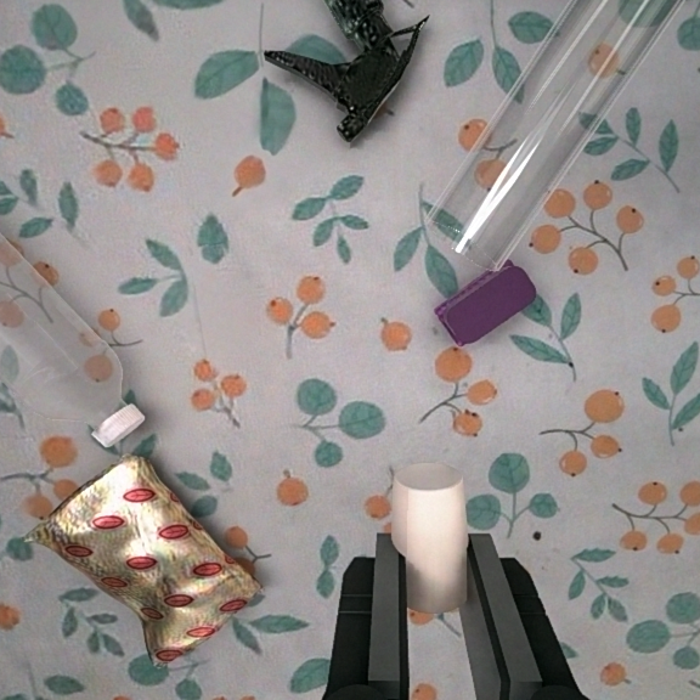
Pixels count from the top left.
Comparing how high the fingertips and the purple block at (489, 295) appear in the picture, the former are lower.
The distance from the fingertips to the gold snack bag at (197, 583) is 297 mm.
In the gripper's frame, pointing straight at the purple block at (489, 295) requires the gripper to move up.
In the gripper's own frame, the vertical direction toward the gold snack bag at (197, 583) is down.
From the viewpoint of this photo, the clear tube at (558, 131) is 83 mm away.
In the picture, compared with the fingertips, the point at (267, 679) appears lower.
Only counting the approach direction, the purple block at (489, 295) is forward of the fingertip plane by 202 mm.
